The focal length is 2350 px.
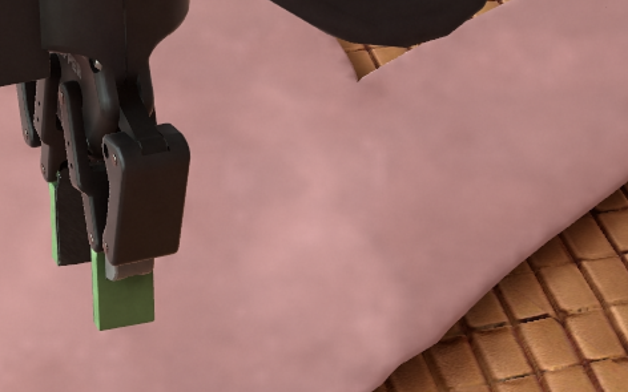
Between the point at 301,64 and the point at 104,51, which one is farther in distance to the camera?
the point at 301,64

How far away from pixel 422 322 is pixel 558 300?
7.4 centimetres

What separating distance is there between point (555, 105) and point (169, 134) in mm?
392

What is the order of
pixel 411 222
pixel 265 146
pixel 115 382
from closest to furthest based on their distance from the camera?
pixel 115 382 < pixel 411 222 < pixel 265 146

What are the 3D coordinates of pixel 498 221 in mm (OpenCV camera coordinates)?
(87, 12, 1117)

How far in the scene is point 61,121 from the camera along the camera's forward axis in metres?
0.933

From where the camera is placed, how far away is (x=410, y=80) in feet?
4.051

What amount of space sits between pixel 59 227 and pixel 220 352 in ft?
0.371

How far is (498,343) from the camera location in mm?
1062

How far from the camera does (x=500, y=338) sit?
3.494ft

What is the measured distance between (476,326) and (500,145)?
0.140 metres

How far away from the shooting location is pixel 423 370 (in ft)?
3.446

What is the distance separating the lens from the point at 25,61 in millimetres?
873

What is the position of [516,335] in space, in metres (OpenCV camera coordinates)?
(0.092, 0.064, 1.070)

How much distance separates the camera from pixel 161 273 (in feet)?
3.607

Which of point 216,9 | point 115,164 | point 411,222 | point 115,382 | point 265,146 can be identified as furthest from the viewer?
point 216,9

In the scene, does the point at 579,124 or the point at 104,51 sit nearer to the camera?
the point at 104,51

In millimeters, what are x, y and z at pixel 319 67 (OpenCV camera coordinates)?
(3, -68, 1240)

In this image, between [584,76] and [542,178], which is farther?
[584,76]

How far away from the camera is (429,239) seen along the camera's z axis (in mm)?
1104

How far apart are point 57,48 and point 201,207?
28.2cm

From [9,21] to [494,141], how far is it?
38.4 centimetres

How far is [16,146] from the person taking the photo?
119.7 centimetres
